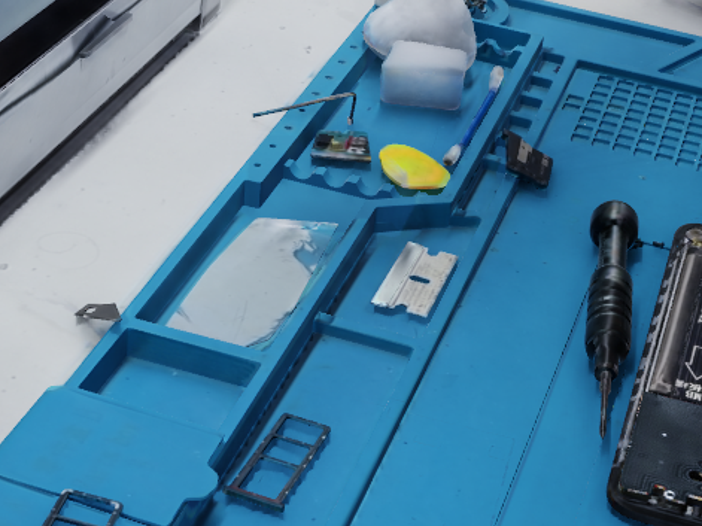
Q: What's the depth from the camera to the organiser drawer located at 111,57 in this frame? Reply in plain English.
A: 0.575m or so.
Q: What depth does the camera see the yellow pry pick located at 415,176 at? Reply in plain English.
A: The yellow pry pick located at 415,176 sits about 0.570m away.
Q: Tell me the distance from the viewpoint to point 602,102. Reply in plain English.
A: I'd estimate 0.645m.
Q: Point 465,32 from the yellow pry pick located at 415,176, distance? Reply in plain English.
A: approx 0.091m
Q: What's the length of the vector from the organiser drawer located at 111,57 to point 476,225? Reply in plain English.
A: They're about 0.138m apart.
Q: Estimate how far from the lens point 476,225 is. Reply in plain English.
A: Close to 0.553m.
